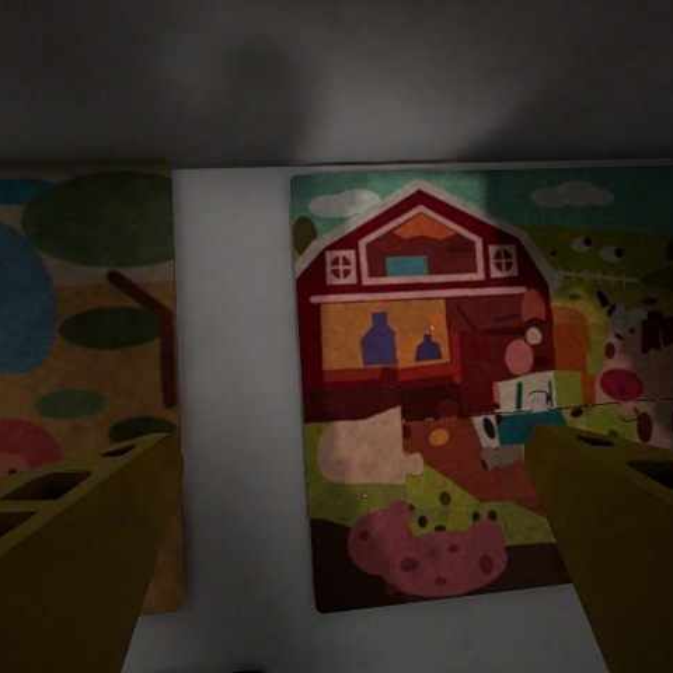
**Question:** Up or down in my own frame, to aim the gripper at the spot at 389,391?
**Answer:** Go down.

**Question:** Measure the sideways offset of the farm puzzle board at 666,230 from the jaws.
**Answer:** 19.0cm right, more or less.

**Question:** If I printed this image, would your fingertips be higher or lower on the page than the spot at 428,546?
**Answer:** In the image, the fingertips appear higher than the spot at 428,546.

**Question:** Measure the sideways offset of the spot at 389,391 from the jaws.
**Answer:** 2.4cm right, more or less.

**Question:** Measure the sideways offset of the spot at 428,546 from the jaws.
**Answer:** 4.4cm right, more or less.

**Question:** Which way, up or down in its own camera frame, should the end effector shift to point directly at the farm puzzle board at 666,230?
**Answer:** The gripper should go up.

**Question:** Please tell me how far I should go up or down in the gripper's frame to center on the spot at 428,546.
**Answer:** Jog 11.1cm down.

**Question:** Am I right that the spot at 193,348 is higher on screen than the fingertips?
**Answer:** Yes.

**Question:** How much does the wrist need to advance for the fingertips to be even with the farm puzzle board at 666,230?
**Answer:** Roughly 14.2cm ahead of the tips.

